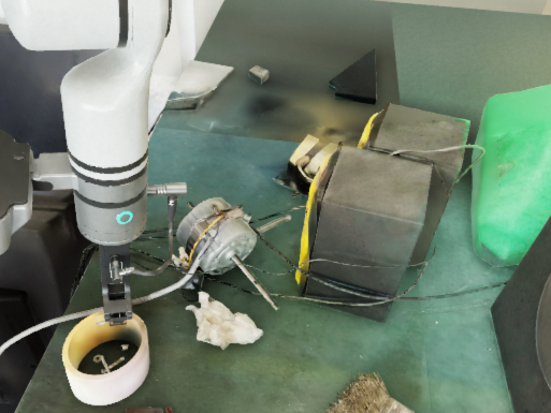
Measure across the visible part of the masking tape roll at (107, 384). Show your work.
Actual span ~ 8.7 cm
Opposite edges: (62, 357), (149, 357)
Apparent span = 149 - 62 = 87 px
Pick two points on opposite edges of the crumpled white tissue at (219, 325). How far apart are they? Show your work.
Actual span ~ 8.4 cm
Opposite edges: (185, 307), (249, 342)
Apparent span = sqrt((249 - 185)**2 + (342 - 307)**2) = 73 px
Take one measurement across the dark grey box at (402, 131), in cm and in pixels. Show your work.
Actual span ~ 11.6 cm
Opposite edges: (367, 124), (465, 144)
Apparent span = sqrt((465 - 367)**2 + (144 - 124)**2) = 100 px
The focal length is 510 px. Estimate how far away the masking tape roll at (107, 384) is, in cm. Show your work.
Distance from the camera = focal length * actual span / apparent span = 510 * 8.7 / 87 = 51.0 cm
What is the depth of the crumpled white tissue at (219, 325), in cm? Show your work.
Distance from the camera = focal length * actual span / apparent span = 510 * 8.4 / 73 = 58.7 cm
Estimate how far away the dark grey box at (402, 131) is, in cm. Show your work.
Distance from the camera = focal length * actual span / apparent span = 510 * 11.6 / 100 = 59.2 cm
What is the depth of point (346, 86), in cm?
99.7
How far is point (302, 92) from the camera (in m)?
1.005
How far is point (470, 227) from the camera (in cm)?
74.6
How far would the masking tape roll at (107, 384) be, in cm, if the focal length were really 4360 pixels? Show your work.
Distance from the camera = focal length * actual span / apparent span = 4360 * 8.7 / 87 = 436.0 cm
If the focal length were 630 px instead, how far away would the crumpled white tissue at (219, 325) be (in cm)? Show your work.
Distance from the camera = focal length * actual span / apparent span = 630 * 8.4 / 73 = 72.5 cm
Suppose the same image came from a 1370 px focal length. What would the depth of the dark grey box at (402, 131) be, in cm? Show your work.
Distance from the camera = focal length * actual span / apparent span = 1370 * 11.6 / 100 = 158.9 cm
